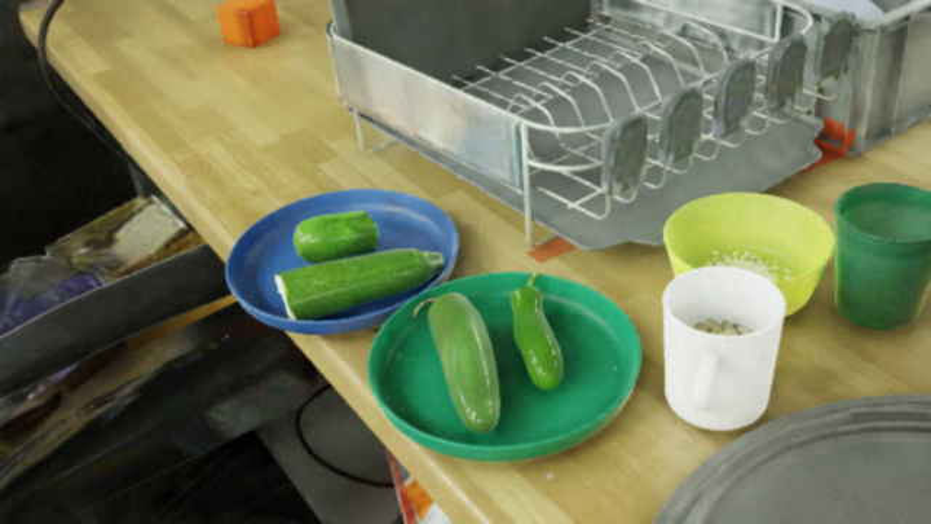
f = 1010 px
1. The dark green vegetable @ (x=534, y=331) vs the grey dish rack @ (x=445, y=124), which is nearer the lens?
The dark green vegetable.
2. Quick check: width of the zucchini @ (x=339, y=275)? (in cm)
3.6 centimeters.
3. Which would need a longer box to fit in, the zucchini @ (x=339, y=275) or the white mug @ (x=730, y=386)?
The zucchini.
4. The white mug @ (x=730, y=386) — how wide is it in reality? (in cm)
6.7 centimeters.
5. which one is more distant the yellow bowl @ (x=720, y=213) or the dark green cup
The yellow bowl.
